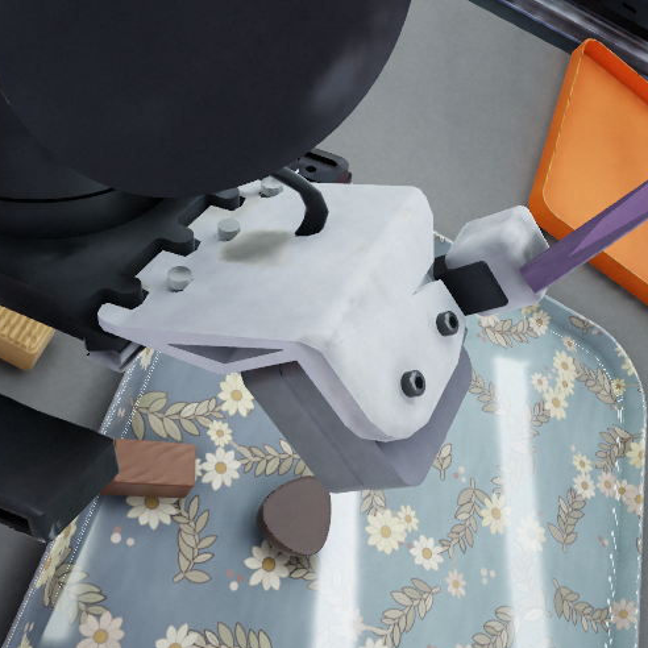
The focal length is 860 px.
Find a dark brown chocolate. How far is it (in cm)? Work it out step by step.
Location: (295, 519)
Edge pixels: (273, 491), (325, 543)
Apparent span = sqrt((325 - 273)**2 + (543 - 491)**2) = 74 px
Physical span ~ 3.2 cm
Depth = focal length * physical span / apparent span = 860 * 3.2 / 74 = 37.2 cm
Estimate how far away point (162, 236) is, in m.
0.195
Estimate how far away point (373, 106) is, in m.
0.538
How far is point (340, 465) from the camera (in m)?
0.182
